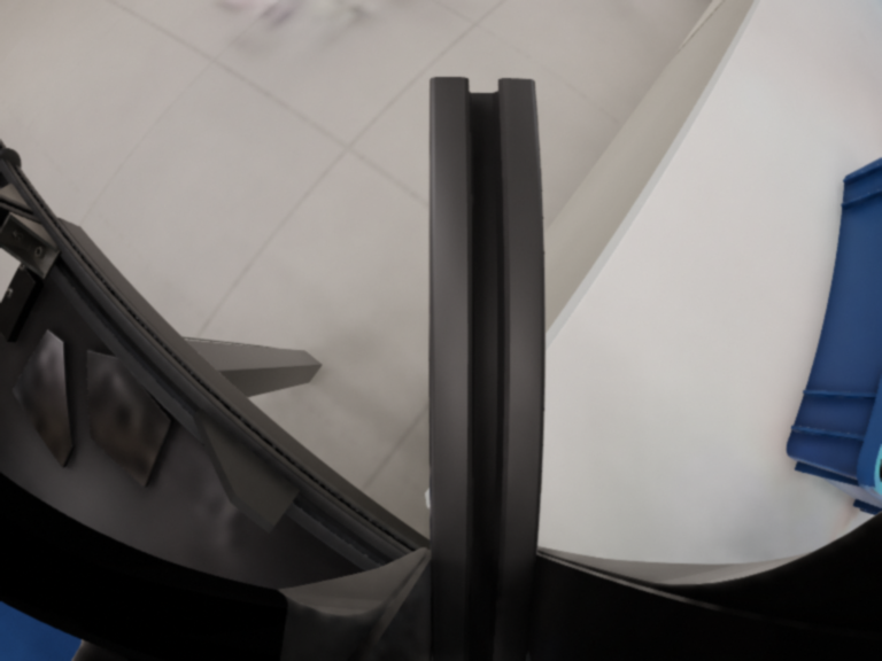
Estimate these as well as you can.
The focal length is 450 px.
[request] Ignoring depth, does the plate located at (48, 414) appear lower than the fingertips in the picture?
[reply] No.
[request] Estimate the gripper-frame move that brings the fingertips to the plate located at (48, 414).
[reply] Left: 23.9 cm, then down: 3.2 cm, then forward: 9.6 cm.
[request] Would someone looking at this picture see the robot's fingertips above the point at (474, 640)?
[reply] Yes.
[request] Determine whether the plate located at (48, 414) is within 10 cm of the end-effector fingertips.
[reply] No.
